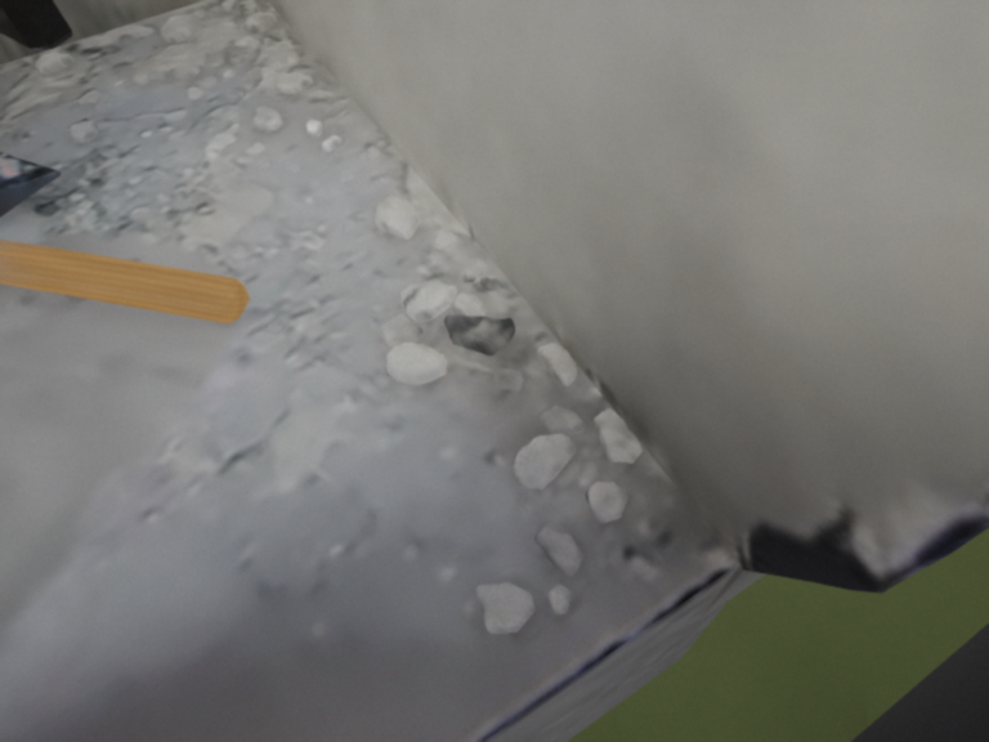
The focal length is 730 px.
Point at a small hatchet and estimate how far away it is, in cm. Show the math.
Location: (130, 280)
Edge pixels: (118, 303), (126, 260)
Apparent size = sqrt((126 - 118)**2 + (303 - 260)**2) = 44 px
Real size ~ 2.9 cm
Depth = focal length * real size / apparent size = 730 * 2.9 / 44 = 48.1 cm
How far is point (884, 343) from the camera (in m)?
0.240
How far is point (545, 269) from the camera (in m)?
0.442
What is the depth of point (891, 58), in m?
0.193
